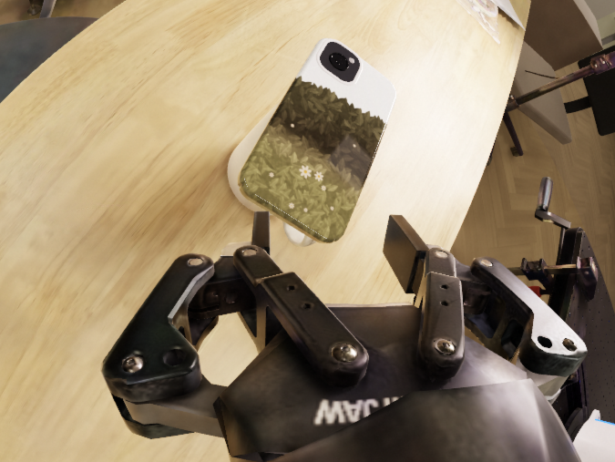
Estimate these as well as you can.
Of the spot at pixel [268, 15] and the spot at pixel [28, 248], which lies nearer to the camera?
the spot at pixel [28, 248]

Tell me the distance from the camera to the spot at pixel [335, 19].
43.3 cm

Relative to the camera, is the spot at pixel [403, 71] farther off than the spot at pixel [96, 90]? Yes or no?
yes

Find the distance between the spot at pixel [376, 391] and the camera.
7.3 cm

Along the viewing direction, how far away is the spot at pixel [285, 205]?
20.4 cm

